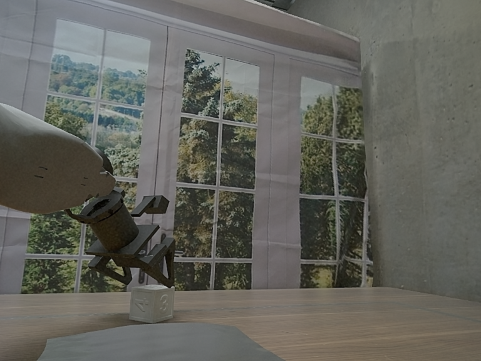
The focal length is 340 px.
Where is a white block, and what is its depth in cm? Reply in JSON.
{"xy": [160, 309], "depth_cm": 55.6}
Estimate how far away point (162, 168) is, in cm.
93.4
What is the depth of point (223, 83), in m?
1.04
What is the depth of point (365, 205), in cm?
115.8
